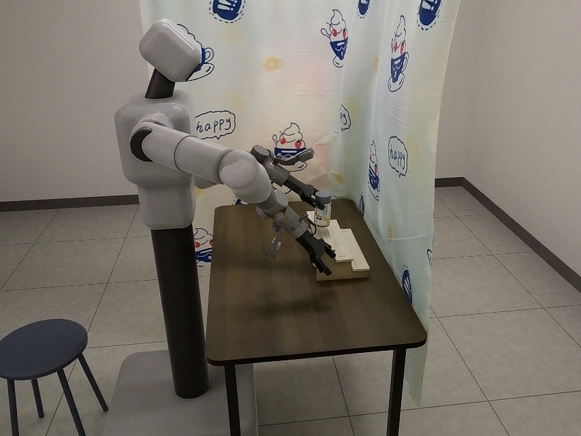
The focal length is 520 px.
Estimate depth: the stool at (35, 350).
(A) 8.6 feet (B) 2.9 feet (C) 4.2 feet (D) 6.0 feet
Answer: D
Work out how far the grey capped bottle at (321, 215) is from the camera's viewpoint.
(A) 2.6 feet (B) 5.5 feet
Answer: B
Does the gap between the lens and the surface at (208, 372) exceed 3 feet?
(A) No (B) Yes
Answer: B
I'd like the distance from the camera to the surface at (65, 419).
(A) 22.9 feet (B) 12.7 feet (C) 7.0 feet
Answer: C
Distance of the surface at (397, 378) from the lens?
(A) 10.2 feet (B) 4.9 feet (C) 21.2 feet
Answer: B
